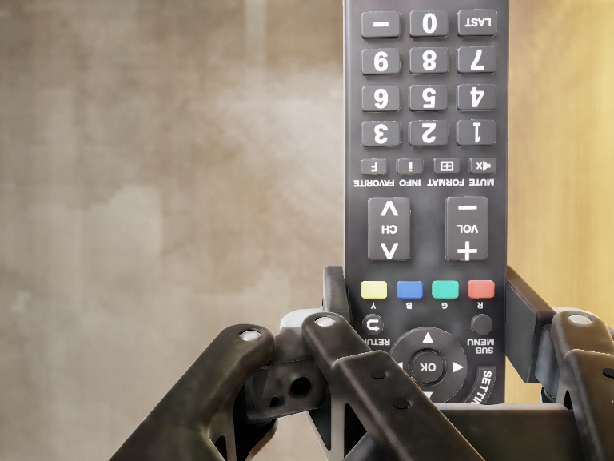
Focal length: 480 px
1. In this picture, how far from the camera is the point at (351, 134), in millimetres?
approx. 145 mm
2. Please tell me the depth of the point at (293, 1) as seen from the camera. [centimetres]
approx. 27.8 cm
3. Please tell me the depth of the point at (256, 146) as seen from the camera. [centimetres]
approx. 28.1 cm
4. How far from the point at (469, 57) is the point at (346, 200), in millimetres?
approx. 55 mm
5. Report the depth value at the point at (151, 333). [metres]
approx. 0.285 m
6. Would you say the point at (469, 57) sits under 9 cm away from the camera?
nope
